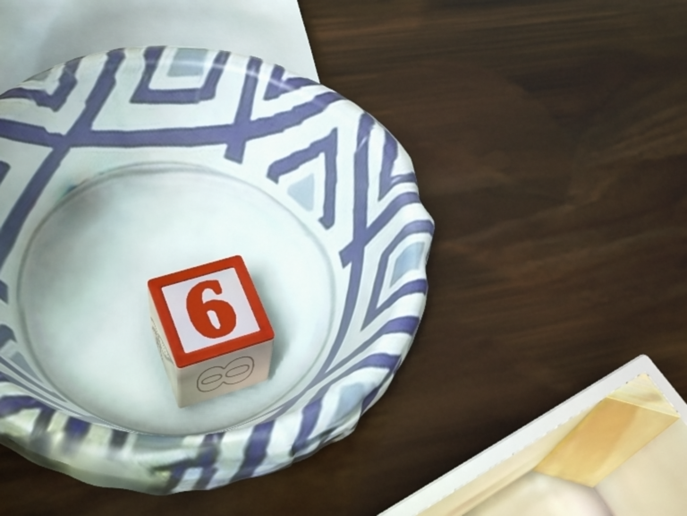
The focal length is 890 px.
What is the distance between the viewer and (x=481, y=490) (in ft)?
0.783

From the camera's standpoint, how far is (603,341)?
30.9cm

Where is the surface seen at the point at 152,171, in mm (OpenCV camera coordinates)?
(-67, -30, 313)

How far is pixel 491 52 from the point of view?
14.81 inches

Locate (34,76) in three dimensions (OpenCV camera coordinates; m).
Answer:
(-0.098, -0.057, 0.282)

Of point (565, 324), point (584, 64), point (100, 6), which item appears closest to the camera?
point (565, 324)

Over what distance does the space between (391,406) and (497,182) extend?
4.07 inches

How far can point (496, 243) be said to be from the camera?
324mm

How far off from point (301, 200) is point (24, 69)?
4.52 inches

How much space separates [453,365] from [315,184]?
7.6 cm

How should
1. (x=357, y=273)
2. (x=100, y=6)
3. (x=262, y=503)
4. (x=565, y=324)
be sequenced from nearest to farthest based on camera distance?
(x=262, y=503), (x=357, y=273), (x=565, y=324), (x=100, y=6)

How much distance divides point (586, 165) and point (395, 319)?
0.140 m

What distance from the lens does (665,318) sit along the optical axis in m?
0.318

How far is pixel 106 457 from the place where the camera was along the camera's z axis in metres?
0.217

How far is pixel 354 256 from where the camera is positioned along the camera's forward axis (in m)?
0.292

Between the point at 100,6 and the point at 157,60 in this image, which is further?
the point at 100,6

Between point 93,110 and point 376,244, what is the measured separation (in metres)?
0.102

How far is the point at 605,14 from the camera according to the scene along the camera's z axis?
0.401 metres

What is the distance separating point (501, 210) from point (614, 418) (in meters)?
0.114

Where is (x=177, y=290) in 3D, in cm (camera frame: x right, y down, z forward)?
(-4.7, 0.9, 25.5)

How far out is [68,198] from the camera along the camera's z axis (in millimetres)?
298

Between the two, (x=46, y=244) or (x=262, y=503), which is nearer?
(x=262, y=503)

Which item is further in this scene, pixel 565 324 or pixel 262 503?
pixel 565 324
